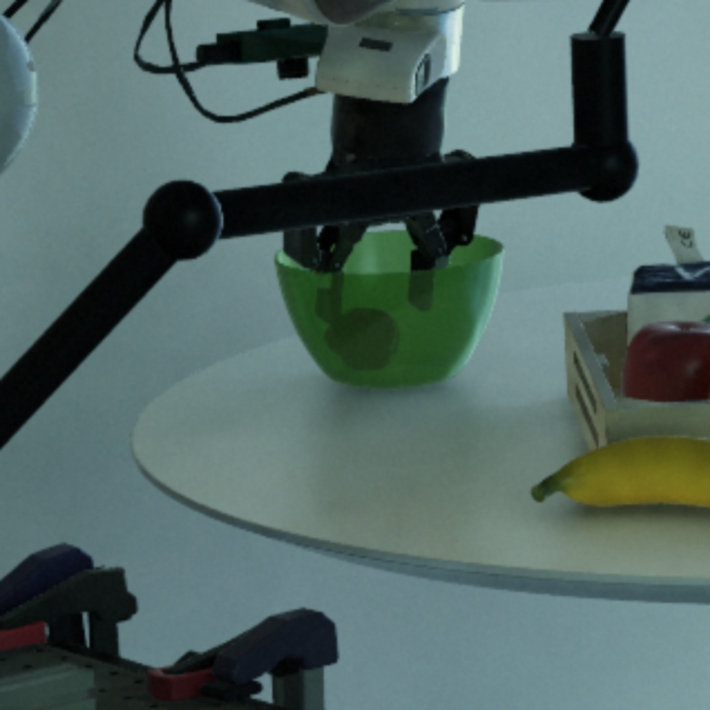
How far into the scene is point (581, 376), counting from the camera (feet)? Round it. About 12 feet
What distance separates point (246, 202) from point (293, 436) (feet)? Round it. About 3 feet
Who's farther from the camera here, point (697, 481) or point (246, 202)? Point (697, 481)
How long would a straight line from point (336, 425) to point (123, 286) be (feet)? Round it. About 3 feet
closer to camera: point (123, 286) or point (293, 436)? Point (123, 286)
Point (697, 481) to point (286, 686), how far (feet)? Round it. About 1 foot
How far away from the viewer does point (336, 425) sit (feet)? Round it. About 12 feet
